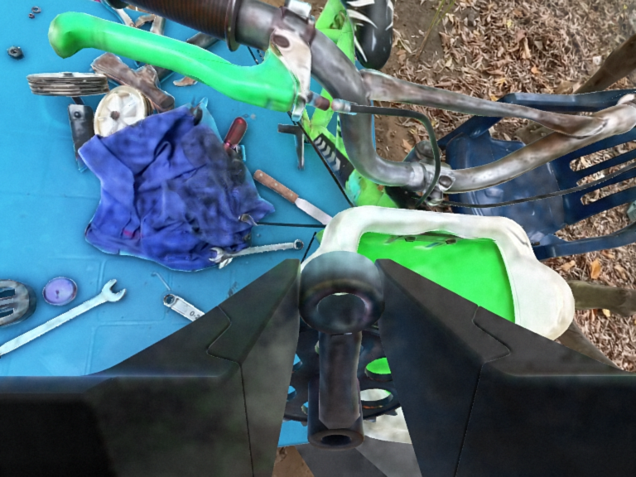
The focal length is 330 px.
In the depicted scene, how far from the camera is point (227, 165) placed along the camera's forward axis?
20.95 inches

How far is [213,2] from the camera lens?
0.154m

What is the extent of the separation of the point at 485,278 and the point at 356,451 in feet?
1.677

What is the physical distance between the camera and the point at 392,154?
4.987 feet

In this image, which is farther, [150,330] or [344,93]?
[150,330]

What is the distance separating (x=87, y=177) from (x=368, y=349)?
0.556m

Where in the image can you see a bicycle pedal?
(23, 303)

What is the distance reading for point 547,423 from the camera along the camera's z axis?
0.102ft

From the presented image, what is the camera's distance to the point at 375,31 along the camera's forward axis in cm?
39.4

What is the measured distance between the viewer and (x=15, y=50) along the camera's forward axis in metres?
0.518

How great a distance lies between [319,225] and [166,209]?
22.0cm

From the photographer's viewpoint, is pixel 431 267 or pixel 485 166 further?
pixel 431 267

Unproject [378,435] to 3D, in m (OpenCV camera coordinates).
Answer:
(0.043, 0.142, 0.238)

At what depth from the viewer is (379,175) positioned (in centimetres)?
26.0

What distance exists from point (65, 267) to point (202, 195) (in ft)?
0.720

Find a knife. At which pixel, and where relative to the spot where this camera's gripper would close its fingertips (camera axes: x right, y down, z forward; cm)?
(261,176), offset (-10.4, -12.0, 48.9)

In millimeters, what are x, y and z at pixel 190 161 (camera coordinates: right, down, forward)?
(-202, -123, 522)

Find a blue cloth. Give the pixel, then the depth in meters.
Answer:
(188,199), 0.479 meters

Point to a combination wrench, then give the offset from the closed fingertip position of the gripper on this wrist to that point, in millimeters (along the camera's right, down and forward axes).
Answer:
(90, 303), offset (-326, 81, 373)

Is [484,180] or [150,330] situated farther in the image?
[150,330]

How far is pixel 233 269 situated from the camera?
0.543m
